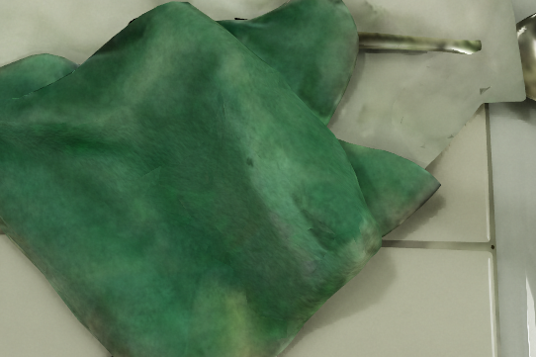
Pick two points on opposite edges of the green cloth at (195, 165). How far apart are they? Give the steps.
Actual size ~ 11.7 cm
Endpoints: (123, 28), (289, 344)
Size in pixels = sqrt((289 - 123)**2 + (344 - 28)**2) = 357 px
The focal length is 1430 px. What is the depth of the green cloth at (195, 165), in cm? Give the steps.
Depth = focal length * actual size / size in pixels = 1430 * 11.7 / 357 = 46.9 cm
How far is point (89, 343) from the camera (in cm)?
47.8
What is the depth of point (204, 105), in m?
0.458
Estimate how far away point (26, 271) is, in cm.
49.0
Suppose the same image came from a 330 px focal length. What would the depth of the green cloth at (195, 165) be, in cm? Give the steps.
Depth = focal length * actual size / size in pixels = 330 * 11.7 / 357 = 10.8 cm
